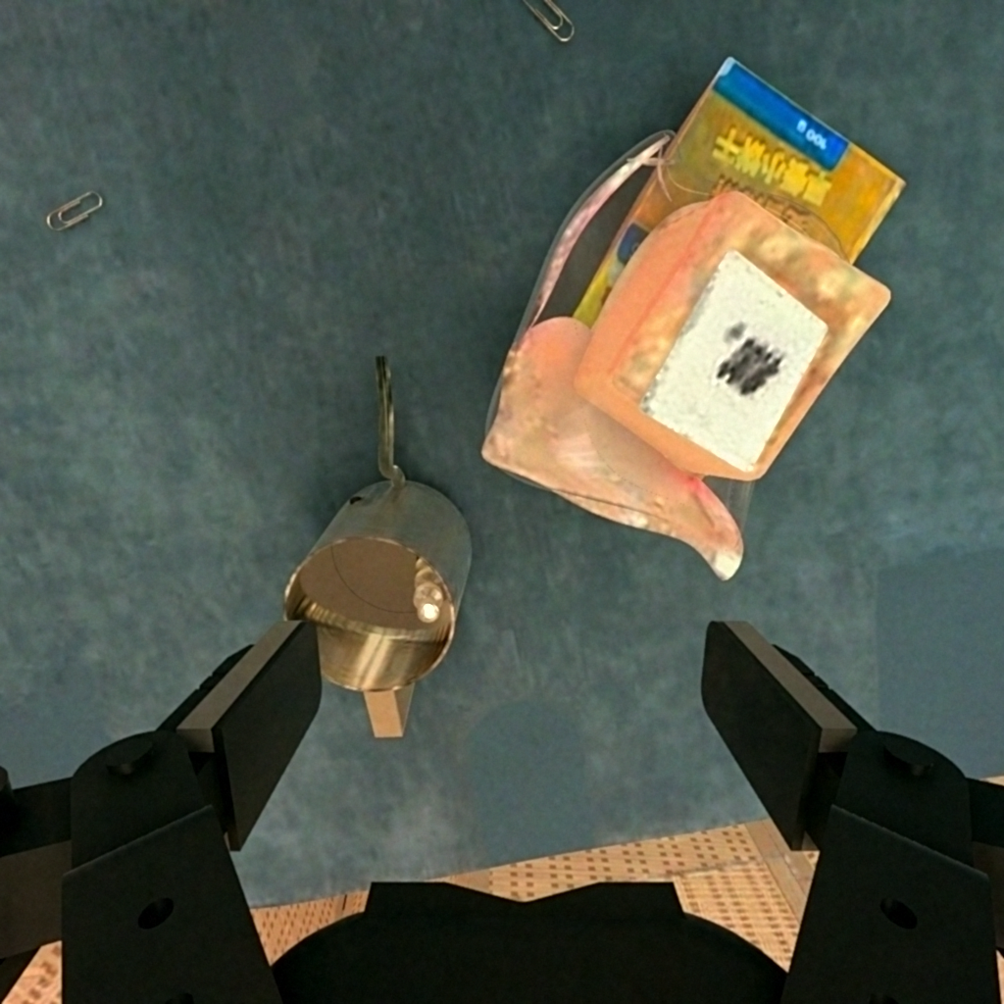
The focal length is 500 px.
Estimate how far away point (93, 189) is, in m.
0.225
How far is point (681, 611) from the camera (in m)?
0.279
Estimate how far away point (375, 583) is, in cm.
27.0
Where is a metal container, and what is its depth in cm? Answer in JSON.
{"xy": [360, 547], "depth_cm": 26.5}
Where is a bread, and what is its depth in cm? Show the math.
Location: (663, 304)
Edge pixels: (585, 508), (764, 193)
Apparent size = √((764 − 585)² + (508 − 193)²) = 362 px
Real size ≈ 13.4 cm
Distance from the camera = focal length × real size / apparent size = 500 × 13.4 / 362 = 18.5 cm
